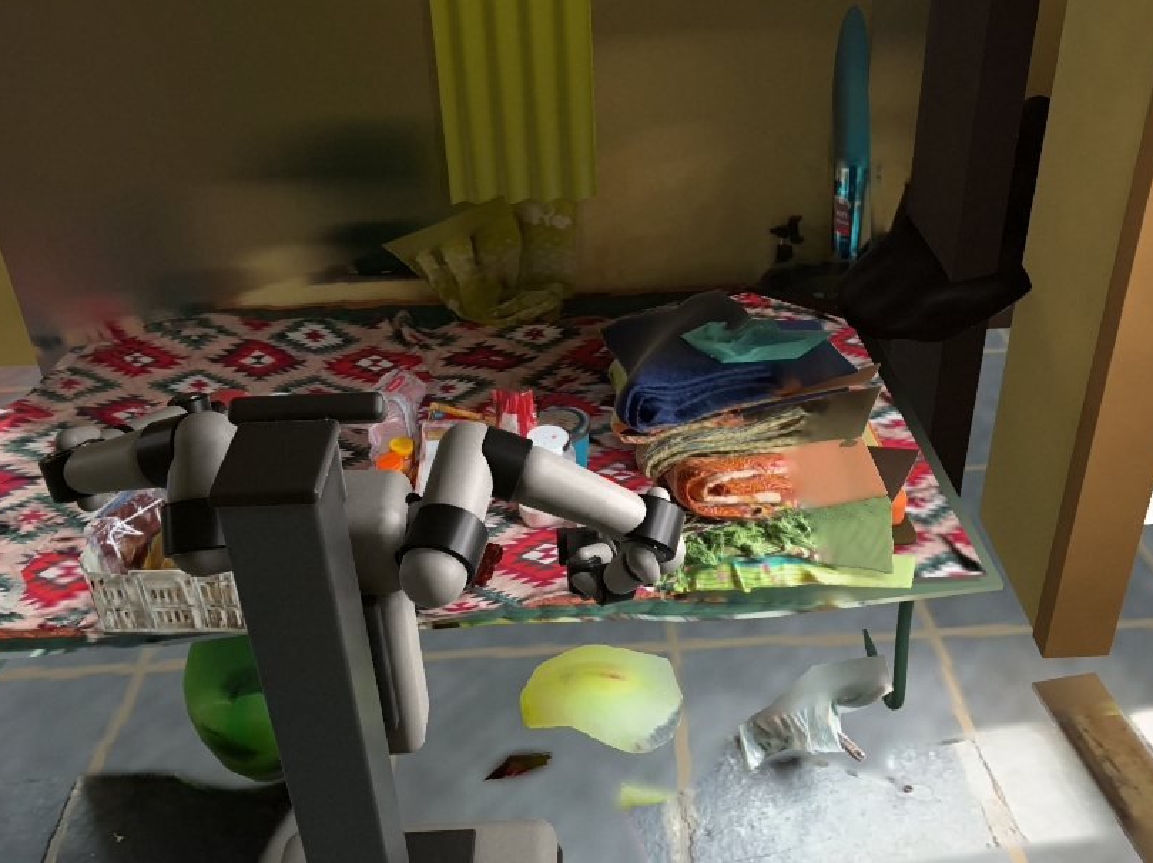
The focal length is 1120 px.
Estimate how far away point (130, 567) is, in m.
1.913
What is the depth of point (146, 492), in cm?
199.8
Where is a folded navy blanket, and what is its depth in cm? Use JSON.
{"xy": [684, 396], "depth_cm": 208.3}
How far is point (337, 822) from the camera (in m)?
1.368
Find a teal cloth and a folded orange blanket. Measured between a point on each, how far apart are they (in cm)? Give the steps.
Teal cloth: pixel (711, 345), depth ≈ 215.1 cm
Folded orange blanket: pixel (763, 483), depth ≈ 197.7 cm
Difference in the image plane ≈ 25.1 cm
Depth difference = 215.1 − 197.7 = 17.4 cm
Total distance = √(difference in the image plane² + depth difference²) = √(25.1² + 17.4²) = 30.5 cm
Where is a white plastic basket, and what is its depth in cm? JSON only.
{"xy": [150, 598], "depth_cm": 186.8}
